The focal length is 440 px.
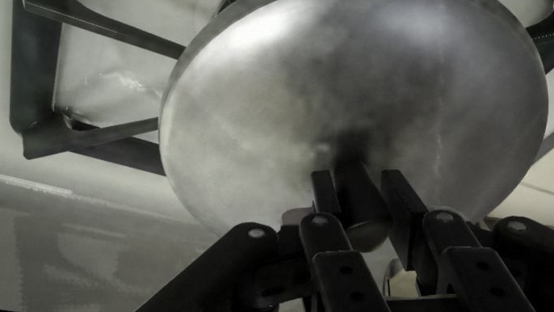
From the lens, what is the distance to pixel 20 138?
0.927 ft

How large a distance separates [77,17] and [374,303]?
16.7cm

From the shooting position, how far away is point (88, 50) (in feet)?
0.836

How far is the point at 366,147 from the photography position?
17.0cm

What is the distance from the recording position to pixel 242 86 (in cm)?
15.2

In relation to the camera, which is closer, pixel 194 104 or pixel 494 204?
pixel 194 104

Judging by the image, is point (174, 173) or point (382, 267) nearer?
point (174, 173)

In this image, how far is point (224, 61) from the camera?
147 mm

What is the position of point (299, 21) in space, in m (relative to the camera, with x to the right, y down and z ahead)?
(0.007, -0.042, 0.137)

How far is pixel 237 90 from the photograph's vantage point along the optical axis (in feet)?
0.503

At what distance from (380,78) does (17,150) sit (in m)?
0.249

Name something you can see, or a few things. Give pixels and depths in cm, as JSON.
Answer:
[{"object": "stove grate", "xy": [30, 72], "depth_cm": 23.4}]

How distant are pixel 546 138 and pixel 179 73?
0.244 metres

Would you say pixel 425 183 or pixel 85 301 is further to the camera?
pixel 85 301

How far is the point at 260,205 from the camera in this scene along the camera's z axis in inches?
7.61

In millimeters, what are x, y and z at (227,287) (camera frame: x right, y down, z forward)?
(-12, 31, 106)

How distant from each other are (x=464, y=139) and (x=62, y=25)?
196 millimetres

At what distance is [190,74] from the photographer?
152 mm
